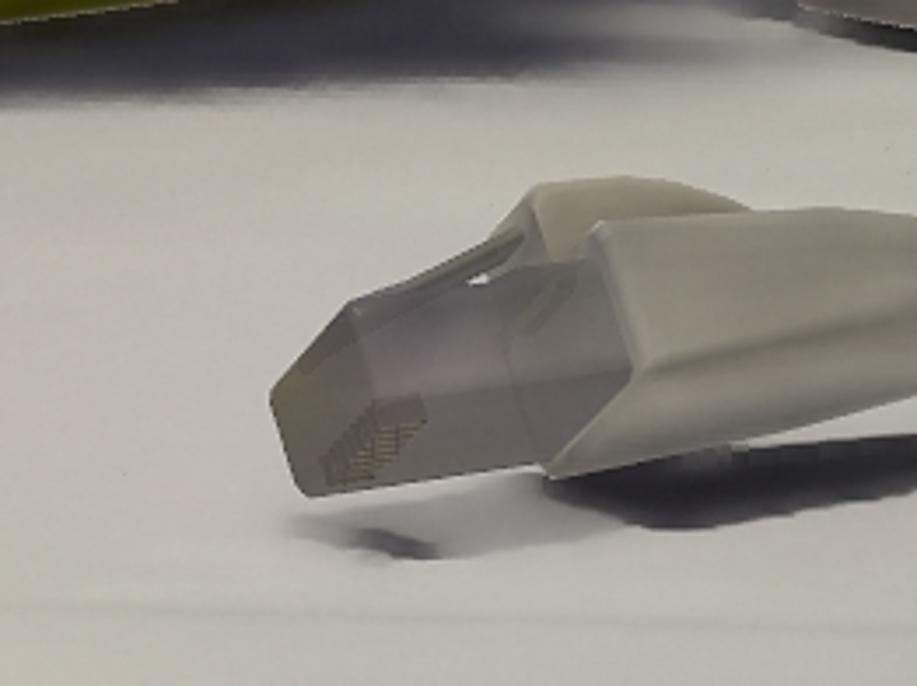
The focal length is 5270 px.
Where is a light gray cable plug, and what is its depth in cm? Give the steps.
Location: (687, 302)
Edge pixels: (628, 175), (683, 451)
Size in pixels = √((683 - 628)² + (451 - 175)²) = 281 px
Real size ≈ 1.6 cm
Depth = focal length × real size / size in pixels = 5270 × 1.6 / 281 = 30.0 cm
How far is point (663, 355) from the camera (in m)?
0.275
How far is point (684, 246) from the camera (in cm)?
27.9
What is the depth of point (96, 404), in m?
0.306
